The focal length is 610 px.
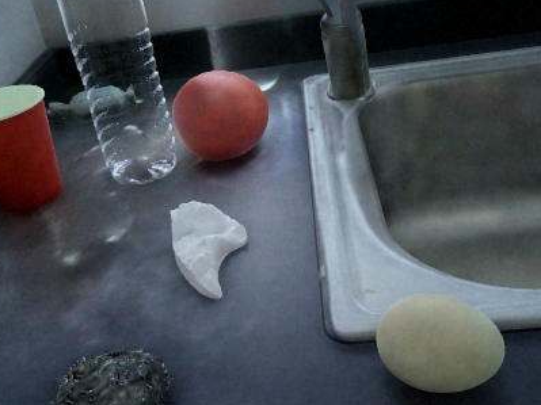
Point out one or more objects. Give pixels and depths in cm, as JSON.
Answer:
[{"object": "red tomato", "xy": [216, 102], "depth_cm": 47.7}, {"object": "clear plastic bottle", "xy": [101, 7], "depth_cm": 42.1}, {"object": "red paper cup", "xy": [0, 153], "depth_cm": 45.1}, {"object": "dark grey scourer", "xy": [102, 394], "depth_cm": 27.3}, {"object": "pale egg", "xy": [467, 343], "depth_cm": 26.3}, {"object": "crumpled white tissue", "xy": [195, 226], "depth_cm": 40.2}]

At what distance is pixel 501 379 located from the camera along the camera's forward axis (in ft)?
0.95

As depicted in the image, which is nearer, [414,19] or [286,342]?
[286,342]

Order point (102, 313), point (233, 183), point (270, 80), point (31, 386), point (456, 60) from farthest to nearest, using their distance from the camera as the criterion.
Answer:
1. point (270, 80)
2. point (456, 60)
3. point (233, 183)
4. point (102, 313)
5. point (31, 386)

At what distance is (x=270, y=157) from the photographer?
51.1cm

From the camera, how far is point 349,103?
57.8 centimetres

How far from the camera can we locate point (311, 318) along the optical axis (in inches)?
13.40

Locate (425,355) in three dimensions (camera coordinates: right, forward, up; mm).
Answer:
(66, 265, -65)

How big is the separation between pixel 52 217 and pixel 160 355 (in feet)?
0.64

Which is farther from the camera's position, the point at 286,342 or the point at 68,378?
the point at 286,342

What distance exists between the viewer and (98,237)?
1.442ft

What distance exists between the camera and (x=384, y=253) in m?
0.38

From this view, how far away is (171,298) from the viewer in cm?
37.0

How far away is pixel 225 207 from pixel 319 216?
76 mm

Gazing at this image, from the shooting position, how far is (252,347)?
1.073 ft

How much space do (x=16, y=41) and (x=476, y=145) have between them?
0.49m

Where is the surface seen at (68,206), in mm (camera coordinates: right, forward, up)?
(-162, 485, -3)

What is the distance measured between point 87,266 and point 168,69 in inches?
14.07
